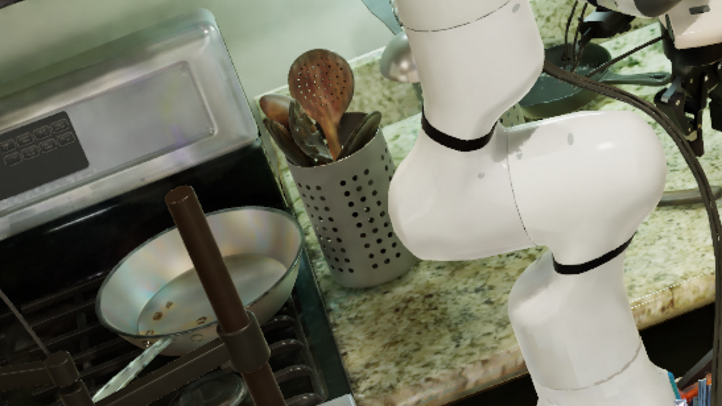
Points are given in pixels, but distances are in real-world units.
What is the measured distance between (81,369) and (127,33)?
457mm

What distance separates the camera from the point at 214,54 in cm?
264.5

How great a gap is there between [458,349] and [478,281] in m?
0.133

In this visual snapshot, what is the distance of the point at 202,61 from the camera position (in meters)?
2.645

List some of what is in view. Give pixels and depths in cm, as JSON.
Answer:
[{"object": "dark wooden spoon", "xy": [370, 127], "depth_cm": 247.0}, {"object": "perforated wooden spoon", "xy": [342, 95], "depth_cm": 253.4}, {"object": "dark wooden utensil", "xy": [283, 137], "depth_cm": 244.8}]

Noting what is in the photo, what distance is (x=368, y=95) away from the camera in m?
2.856

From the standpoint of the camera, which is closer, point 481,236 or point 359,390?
point 481,236

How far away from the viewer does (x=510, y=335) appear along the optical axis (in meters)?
2.354

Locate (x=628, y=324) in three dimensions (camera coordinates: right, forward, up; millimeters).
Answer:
(249, 1958, -113)

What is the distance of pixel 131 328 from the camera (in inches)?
101.18

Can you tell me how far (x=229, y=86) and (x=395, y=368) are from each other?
48.7 centimetres

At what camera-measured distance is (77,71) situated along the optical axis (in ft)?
8.661

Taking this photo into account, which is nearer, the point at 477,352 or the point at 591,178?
the point at 591,178

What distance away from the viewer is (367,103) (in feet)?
9.385

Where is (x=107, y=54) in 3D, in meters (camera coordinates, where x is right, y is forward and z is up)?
(-0.318, 2.653, 0.186)

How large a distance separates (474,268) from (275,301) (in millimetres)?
239

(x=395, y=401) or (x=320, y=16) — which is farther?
(x=320, y=16)

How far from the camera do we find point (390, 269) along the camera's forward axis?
8.278ft
